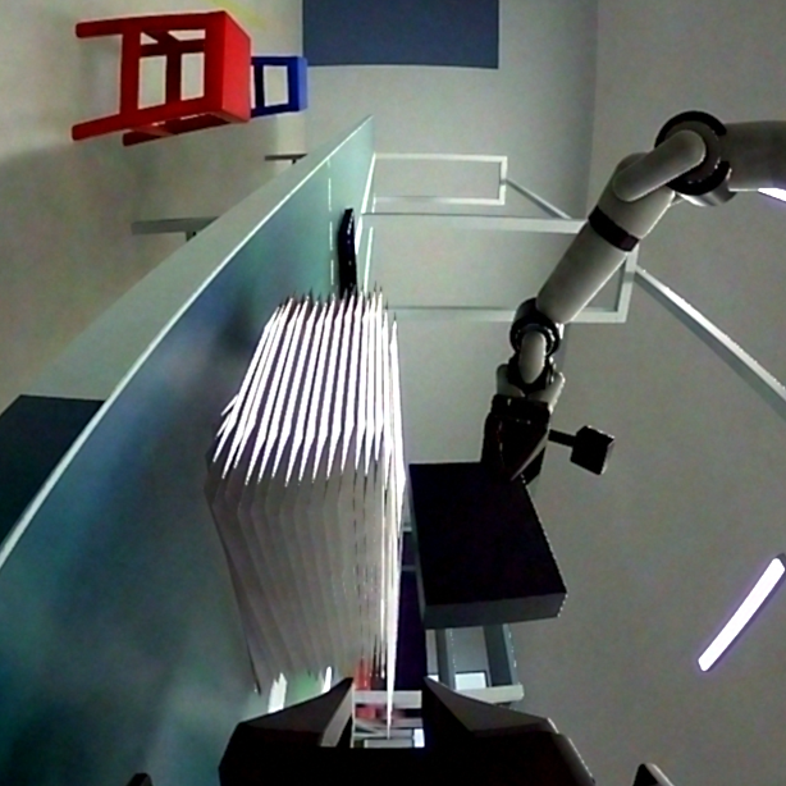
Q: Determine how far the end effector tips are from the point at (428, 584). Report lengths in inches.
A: approx. 8.2 in
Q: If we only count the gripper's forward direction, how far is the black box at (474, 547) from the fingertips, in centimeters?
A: approx. 23.4 cm
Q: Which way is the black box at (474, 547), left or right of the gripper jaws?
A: right
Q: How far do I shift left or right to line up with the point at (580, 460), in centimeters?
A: 22.0 cm right
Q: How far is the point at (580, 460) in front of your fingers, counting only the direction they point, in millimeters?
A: approx. 372 mm
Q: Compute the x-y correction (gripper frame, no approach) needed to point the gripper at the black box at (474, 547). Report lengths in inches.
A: 2.9 in right; 0.6 in down
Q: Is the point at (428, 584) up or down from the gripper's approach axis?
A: down
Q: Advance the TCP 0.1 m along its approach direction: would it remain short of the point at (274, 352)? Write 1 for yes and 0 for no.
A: 0
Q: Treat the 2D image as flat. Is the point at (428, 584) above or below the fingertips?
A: above
